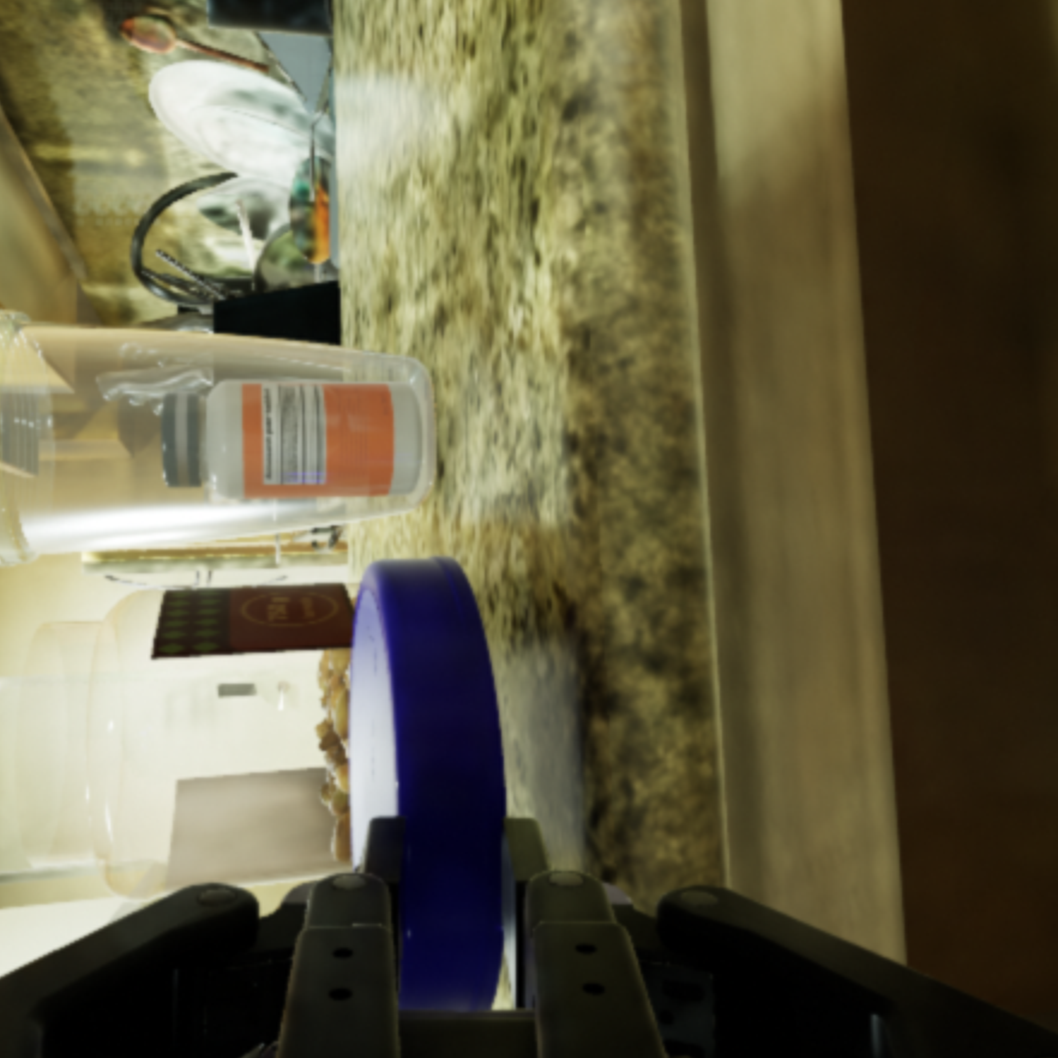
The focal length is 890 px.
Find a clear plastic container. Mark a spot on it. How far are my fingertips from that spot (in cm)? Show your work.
Where the fingertips would meet: pixel (453, 867), depth ≈ 17.6 cm
Clear plastic container: pixel (154, 418), depth ≈ 32.7 cm
Forward = object depth − fingertip depth = 32.7 − 17.6 = 15.1 cm
Right of the fingertips ≈ -10.7 cm
Down from the fingertips ≈ -10.2 cm
Straight-line distance = √(forward² + right² + down²) = √(15.1² + (-10.7)² + (-10.2)²) = 21.1 cm
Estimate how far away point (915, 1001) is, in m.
0.099
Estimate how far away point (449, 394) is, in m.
0.348
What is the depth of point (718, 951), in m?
0.117
